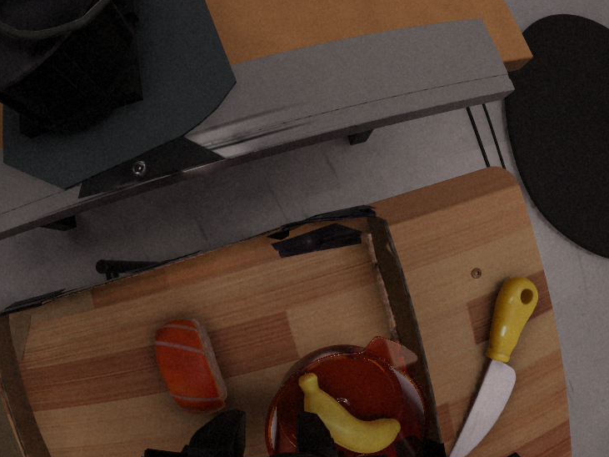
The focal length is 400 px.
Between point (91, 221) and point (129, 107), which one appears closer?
point (129, 107)

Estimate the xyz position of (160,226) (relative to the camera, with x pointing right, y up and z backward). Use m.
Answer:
(-0.283, 0.003, -0.756)

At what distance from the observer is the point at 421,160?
788mm

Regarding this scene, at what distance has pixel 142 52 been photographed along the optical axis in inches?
9.03

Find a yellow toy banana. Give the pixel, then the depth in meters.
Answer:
(336, 419), 0.205 meters

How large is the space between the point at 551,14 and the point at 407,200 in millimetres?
1029

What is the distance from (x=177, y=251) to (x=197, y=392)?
589 millimetres

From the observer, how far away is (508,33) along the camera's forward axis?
0.268 meters

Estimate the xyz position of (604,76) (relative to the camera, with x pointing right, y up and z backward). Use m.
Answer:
(0.784, 0.381, -0.788)

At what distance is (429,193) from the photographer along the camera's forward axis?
23.9 centimetres

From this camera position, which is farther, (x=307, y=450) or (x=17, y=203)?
(x=17, y=203)

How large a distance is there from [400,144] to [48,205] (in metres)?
0.689

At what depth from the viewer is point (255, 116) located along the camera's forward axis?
0.762ft

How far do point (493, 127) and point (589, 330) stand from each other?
0.536 m

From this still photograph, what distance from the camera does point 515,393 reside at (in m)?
0.230

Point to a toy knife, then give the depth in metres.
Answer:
(513, 317), 0.218 metres

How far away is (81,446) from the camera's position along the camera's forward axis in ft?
0.706

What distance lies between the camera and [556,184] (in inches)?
30.10
